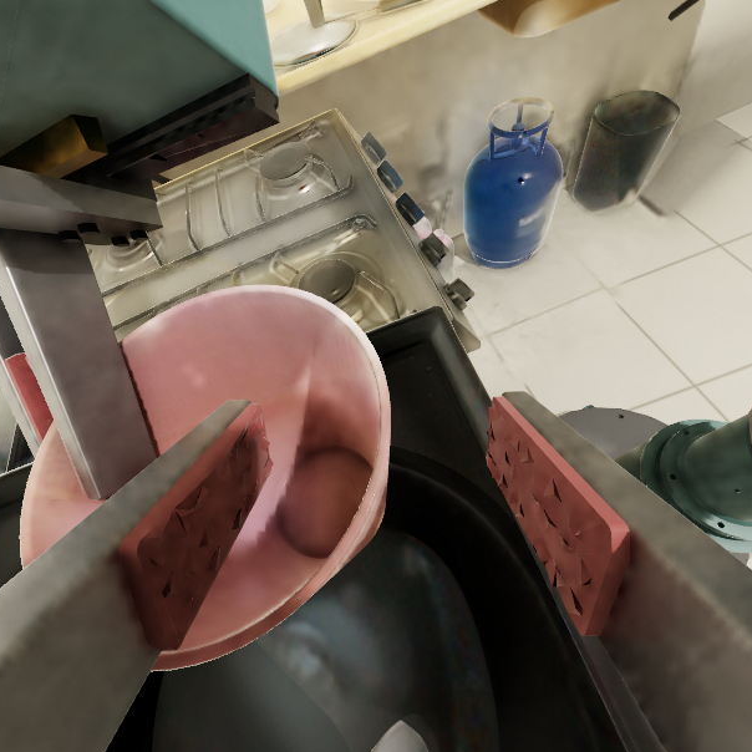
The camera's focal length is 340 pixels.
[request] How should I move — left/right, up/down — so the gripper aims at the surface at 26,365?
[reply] 9.4 cm to the left; 1.0 cm up
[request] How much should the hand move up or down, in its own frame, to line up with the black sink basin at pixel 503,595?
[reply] 21.8 cm down
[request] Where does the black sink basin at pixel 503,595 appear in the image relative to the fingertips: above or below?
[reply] Below
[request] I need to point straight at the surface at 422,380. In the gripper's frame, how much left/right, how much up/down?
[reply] 3.8 cm to the right; 5.7 cm down
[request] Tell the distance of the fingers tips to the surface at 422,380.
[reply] 22.4 cm
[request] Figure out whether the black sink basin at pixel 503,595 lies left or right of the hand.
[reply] Right
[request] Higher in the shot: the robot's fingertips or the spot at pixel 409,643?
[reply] The robot's fingertips
